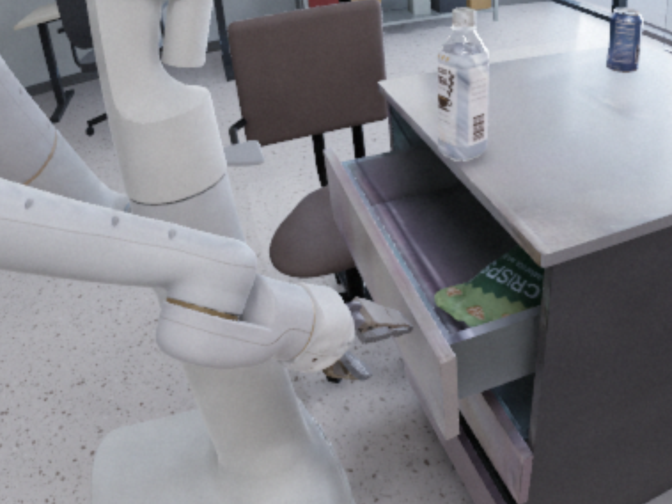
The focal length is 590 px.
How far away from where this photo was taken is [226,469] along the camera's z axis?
104.0 cm

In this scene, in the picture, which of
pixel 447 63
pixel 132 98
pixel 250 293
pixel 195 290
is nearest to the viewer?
pixel 195 290

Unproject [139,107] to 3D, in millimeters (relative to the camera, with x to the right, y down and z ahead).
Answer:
(-236, -162, 660)

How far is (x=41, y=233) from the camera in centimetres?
47.5

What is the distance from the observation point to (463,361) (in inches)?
28.04

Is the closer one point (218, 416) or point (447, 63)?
point (447, 63)

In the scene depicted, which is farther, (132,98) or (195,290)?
(132,98)

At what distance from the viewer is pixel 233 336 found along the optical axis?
53.2 centimetres

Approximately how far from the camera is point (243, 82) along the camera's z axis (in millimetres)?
1504

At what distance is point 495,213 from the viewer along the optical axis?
688 millimetres

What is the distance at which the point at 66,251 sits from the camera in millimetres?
486

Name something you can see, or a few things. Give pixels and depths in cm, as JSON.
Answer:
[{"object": "clear plastic bottle", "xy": [460, 80], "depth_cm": 70.8}, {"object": "soda can", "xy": [630, 31], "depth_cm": 94.9}]

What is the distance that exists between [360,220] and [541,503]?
1.874ft

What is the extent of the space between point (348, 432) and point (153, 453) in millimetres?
544

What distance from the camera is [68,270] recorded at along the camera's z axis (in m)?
0.495

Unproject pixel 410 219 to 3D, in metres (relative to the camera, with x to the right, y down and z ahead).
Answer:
(0.140, -0.061, 1.103)

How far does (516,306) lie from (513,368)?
0.104 meters

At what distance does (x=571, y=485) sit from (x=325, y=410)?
2.554ft
